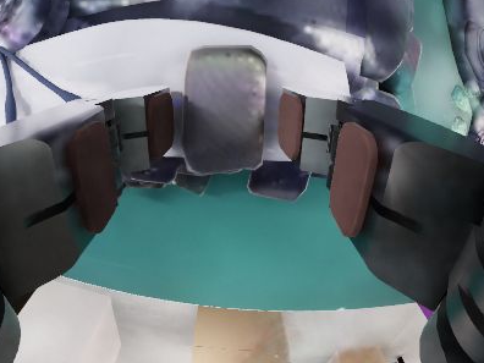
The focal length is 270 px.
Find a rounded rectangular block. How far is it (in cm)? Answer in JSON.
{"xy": [218, 130], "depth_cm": 14.1}
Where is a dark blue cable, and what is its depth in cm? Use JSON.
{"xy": [66, 95], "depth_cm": 13.6}
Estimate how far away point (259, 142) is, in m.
0.15
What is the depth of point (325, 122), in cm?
10.4
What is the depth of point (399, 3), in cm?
13.5
